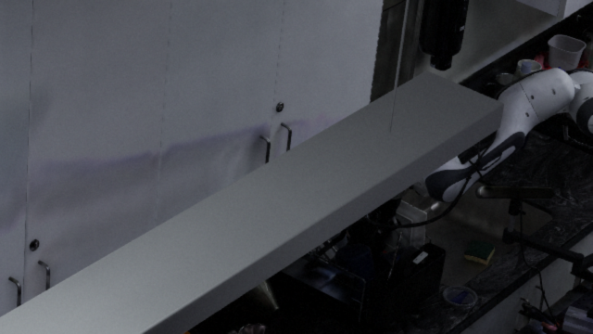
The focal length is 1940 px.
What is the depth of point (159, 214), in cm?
410.0
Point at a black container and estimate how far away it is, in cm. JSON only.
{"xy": [411, 261], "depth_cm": 481.0}
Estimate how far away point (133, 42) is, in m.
3.783
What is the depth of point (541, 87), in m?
4.566
